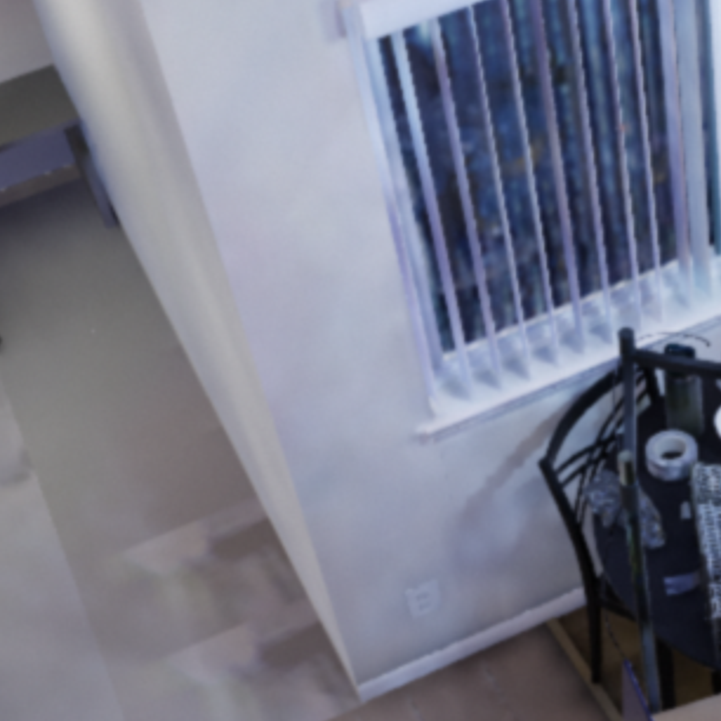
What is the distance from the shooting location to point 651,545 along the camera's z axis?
3.816m

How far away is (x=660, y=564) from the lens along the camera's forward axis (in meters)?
3.813

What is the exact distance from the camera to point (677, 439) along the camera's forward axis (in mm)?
4032

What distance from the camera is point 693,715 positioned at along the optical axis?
3.318 meters

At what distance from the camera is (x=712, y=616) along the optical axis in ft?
11.652

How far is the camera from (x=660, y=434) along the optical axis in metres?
4.046
